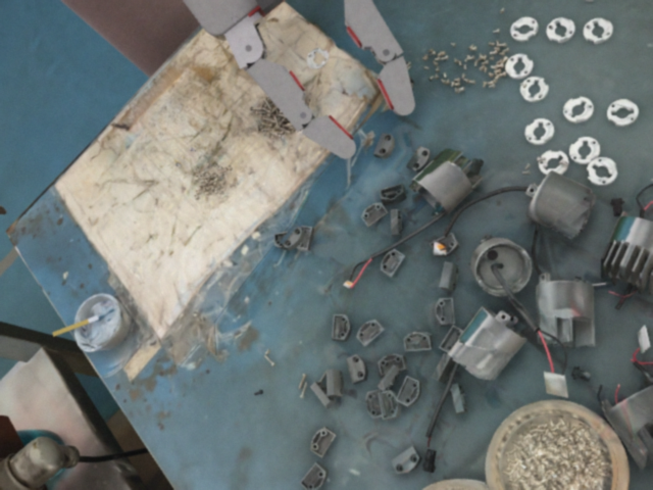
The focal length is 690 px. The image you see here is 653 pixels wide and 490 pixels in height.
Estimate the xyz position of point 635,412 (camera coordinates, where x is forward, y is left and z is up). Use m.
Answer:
(0.484, -0.217, -0.118)

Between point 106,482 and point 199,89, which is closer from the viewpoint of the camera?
point 199,89

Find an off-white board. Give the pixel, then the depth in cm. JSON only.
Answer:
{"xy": [134, 233], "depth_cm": 74.7}

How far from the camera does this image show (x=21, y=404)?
3.886 feet

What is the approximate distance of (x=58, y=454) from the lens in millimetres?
833

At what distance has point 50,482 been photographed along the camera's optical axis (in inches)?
43.89

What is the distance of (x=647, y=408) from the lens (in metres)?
0.482

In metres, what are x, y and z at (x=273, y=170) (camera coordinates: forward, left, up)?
(0.709, 0.054, 0.076)

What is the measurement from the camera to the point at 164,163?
2.516 feet

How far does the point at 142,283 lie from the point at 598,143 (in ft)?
1.522

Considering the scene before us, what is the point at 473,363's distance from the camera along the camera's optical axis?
1.776 feet

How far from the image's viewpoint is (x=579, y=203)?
54.7 centimetres

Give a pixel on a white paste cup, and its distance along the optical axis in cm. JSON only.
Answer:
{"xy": [117, 320], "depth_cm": 71.3}

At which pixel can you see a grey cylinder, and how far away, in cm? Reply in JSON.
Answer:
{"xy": [483, 347], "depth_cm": 53.9}

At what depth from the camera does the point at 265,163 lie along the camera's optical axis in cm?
71.6

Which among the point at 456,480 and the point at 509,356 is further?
the point at 509,356

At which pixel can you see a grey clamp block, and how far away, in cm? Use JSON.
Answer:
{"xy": [383, 144], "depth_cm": 66.5}

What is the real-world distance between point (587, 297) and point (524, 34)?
0.893 feet

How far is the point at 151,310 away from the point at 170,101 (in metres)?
0.248

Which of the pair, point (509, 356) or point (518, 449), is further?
point (509, 356)

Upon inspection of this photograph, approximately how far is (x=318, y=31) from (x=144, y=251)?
302 millimetres

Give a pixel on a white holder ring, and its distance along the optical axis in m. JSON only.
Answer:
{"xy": [611, 167], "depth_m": 0.584}
